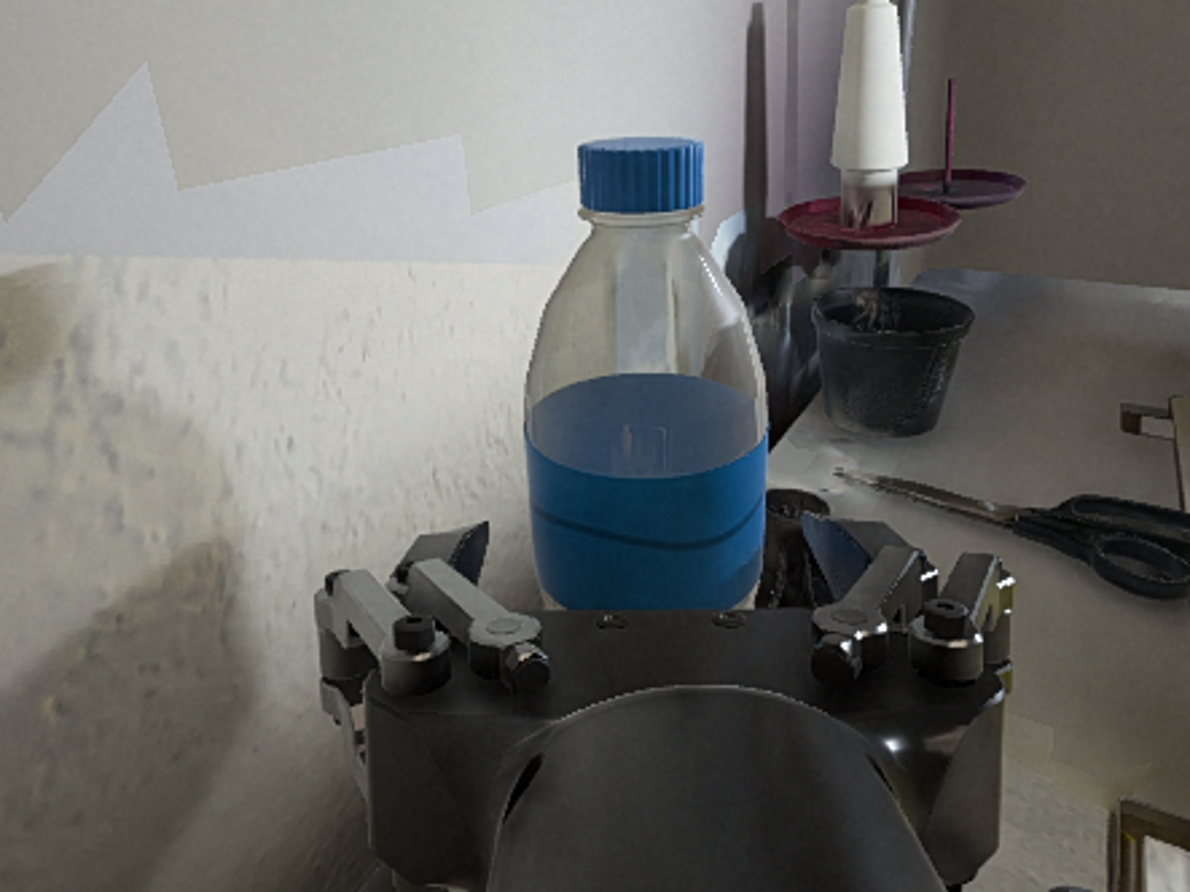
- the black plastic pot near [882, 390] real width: 0.084 m
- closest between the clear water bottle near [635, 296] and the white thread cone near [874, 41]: the clear water bottle
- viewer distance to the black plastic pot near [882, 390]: 0.522 m
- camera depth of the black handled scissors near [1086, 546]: 0.400 m
